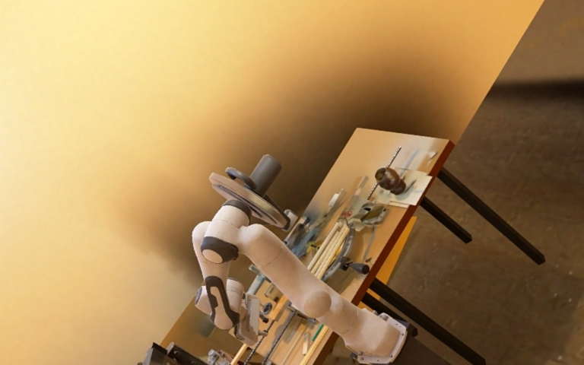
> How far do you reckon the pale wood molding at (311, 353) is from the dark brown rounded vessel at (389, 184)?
approx. 2.3ft
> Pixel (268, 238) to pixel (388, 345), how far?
approx. 1.8ft
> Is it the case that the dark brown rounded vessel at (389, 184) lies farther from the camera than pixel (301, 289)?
yes
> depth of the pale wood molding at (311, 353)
approx. 10.8ft
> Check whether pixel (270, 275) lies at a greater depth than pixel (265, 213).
no
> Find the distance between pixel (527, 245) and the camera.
approx. 12.4ft
